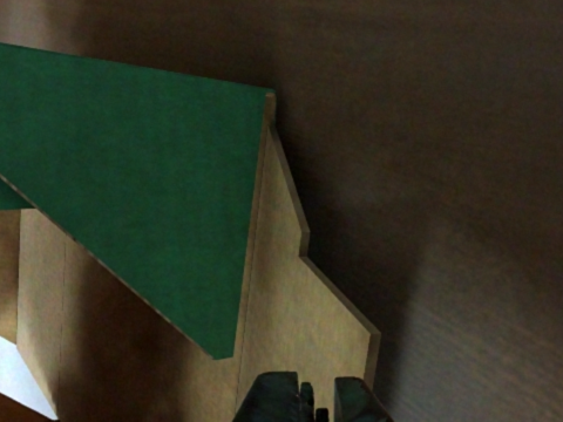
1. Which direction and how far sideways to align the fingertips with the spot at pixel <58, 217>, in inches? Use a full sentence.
I need to move sideways to line up with the spot at pixel <58, 217>, and the move is 2.4 inches to the left.
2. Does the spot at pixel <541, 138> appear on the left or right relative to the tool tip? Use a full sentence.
Horizontally, the spot at pixel <541, 138> is offset from the gripper to the right.
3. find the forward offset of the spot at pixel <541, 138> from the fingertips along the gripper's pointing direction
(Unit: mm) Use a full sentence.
The forward distance from the fingertips along the approach axis to the spot at pixel <541, 138> is 39 millimetres.
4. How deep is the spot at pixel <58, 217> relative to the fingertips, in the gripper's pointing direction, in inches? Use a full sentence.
The approach-axis offset between the TCP and the spot at pixel <58, 217> is 2.2 inches.
